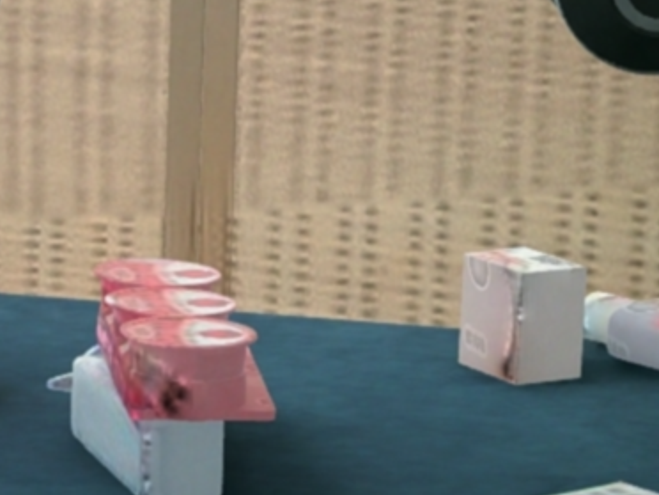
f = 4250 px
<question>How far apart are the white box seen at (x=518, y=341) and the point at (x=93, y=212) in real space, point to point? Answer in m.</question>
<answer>1.01</answer>
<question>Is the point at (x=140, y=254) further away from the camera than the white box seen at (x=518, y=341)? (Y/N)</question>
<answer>Y</answer>
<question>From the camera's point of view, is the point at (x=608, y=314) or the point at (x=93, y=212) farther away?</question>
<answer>point at (x=93, y=212)</answer>
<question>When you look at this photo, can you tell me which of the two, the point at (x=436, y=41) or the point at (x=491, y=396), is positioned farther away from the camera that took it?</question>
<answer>point at (x=436, y=41)</answer>
